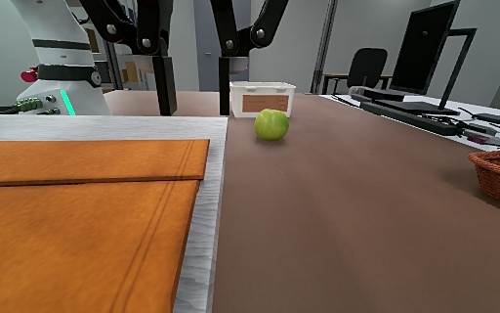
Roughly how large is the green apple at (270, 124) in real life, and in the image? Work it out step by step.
Actual size ≈ 8.1 cm
Edge pixels: (254, 122), (287, 128)
Size in pixels = √((287 - 254)² + (128 - 122)²) = 34 px
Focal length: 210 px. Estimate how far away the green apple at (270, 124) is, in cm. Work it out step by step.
Distance from the camera = focal length · actual size / size in pixels = 210 · 8.1 / 34 = 50.0 cm
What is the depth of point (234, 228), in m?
0.244
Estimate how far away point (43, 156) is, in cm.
16.2
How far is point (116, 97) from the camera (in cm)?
101.4
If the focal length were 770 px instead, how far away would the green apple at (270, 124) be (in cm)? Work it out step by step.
Distance from the camera = focal length · actual size / size in pixels = 770 · 8.1 / 34 = 183.4 cm
